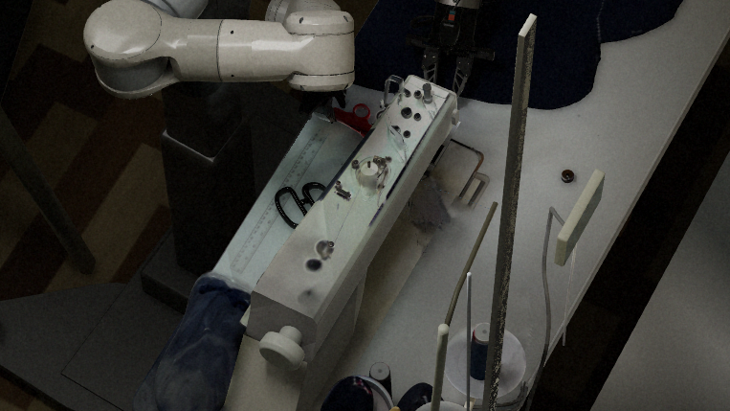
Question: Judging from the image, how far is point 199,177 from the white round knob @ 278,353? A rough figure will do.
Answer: About 62 cm.

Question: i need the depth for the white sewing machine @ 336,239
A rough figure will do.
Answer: The camera is 401 cm from the white sewing machine @ 336,239.

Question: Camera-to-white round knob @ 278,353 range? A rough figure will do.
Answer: Somewhere near 395 cm.

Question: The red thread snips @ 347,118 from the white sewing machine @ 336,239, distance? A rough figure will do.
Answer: approx 40 cm

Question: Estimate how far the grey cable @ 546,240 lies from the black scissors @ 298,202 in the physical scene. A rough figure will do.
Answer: It comes to 50 cm.

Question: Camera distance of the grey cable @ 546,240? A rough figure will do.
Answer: 396 cm, roughly.

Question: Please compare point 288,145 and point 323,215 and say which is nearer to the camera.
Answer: The nearer one is point 323,215.

